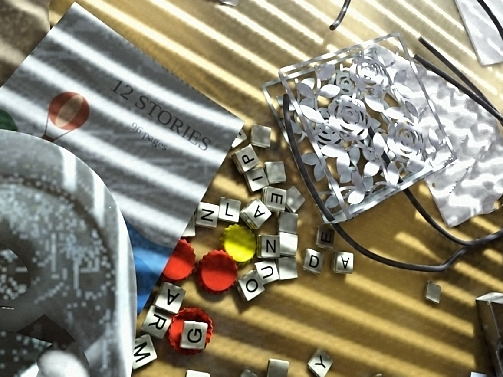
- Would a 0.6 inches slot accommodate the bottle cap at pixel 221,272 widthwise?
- Nope
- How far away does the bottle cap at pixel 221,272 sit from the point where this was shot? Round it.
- 14 inches
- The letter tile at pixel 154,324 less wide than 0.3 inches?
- Nope
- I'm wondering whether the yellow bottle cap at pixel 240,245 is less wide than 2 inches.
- Yep
